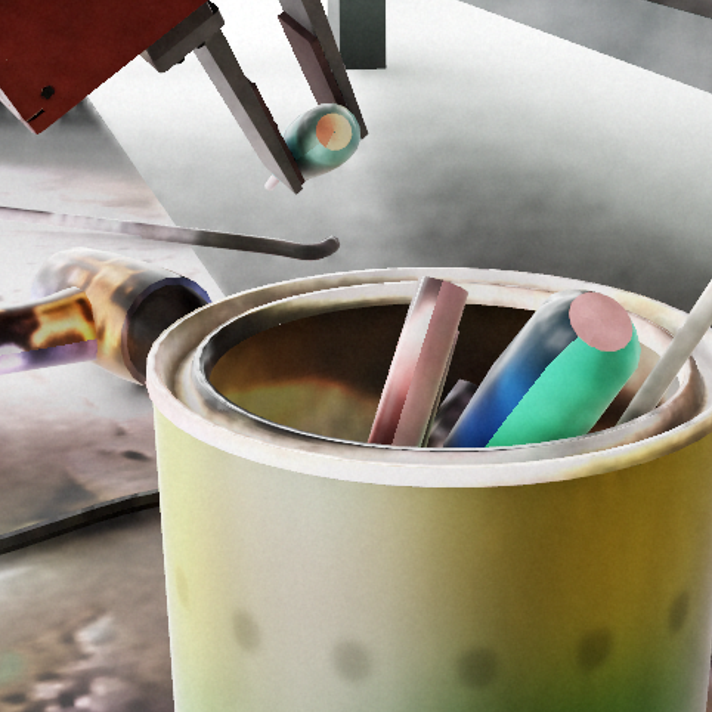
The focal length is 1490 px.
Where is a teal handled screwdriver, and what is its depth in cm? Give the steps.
Position in the image: (339, 130)
Endpoints: (309, 109), (338, 166)
Size in pixels = √((338 − 309)² + (166 − 109)²) = 64 px
Physical size ≈ 2.2 cm
Distance = focal length × physical size ÷ size in pixels = 1490 × 2.2 ÷ 64 = 51.2 cm
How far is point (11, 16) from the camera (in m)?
0.397
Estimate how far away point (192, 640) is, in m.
0.397
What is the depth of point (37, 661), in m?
0.547
